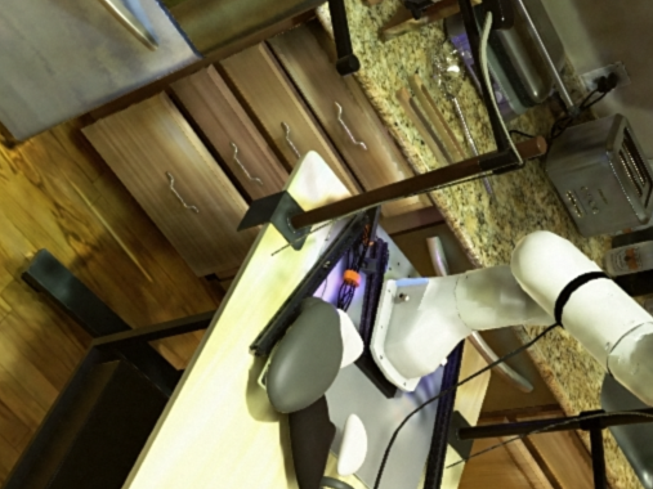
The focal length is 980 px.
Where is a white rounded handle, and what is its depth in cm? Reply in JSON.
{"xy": [356, 458], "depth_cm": 161.6}
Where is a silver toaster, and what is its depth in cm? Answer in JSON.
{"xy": [617, 174], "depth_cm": 238.7}
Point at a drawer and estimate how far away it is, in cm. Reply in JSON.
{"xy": [271, 108], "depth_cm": 212.9}
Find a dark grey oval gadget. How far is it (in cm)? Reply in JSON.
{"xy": [300, 389], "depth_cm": 153.8}
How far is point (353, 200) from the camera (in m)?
1.615
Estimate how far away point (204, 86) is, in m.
2.158
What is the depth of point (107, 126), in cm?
230.5
